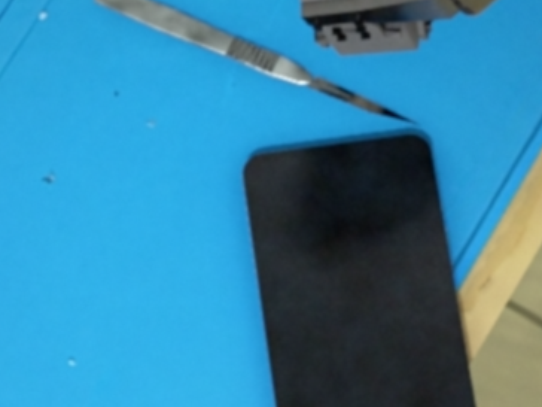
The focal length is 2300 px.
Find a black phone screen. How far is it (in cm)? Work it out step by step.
Pixel: (384, 285)
Edge pixels: (271, 376), (465, 348)
Size in pixels = √((465 − 271)² + (376 − 348)²) = 196 px
Actual size ≈ 7.1 cm
Distance = focal length × actual size / size in pixels = 2300 × 7.1 / 196 = 83.3 cm
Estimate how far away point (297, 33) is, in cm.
89.2
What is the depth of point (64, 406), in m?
0.847
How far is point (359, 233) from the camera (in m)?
0.855
